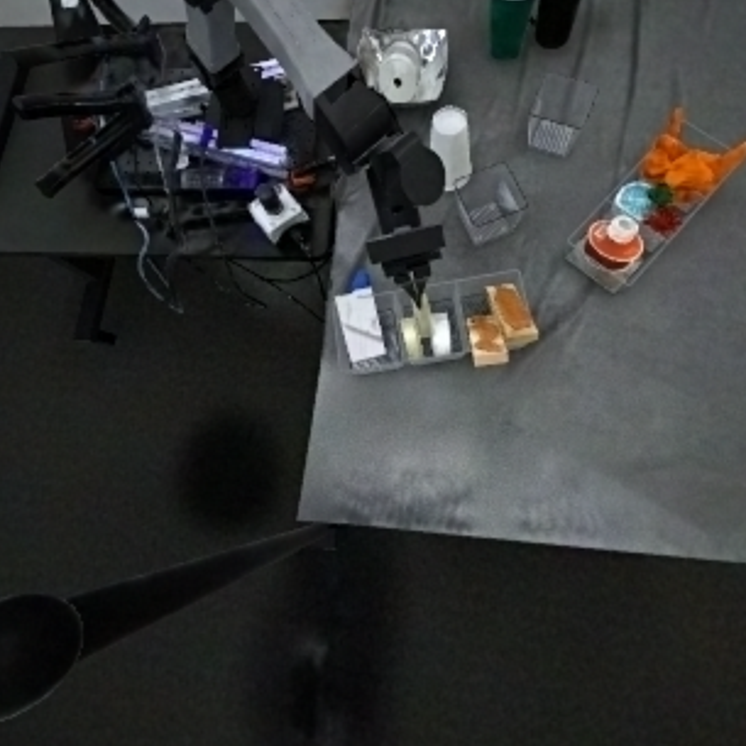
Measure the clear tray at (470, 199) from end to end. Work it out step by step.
True span ≈ 11.7 cm
Endpoints: (478, 171), (504, 234)
Apparent span = √((504 - 478)² + (234 - 171)²) = 68 px
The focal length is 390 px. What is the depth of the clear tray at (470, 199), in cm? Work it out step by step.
Depth = focal length × true span / apparent span = 390 × 11.7 / 68 = 67.1 cm
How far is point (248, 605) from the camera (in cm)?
132.5
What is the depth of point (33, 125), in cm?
87.2
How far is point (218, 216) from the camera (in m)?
0.77
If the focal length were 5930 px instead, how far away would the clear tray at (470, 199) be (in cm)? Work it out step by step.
Depth = focal length × true span / apparent span = 5930 × 11.7 / 68 = 1020.3 cm
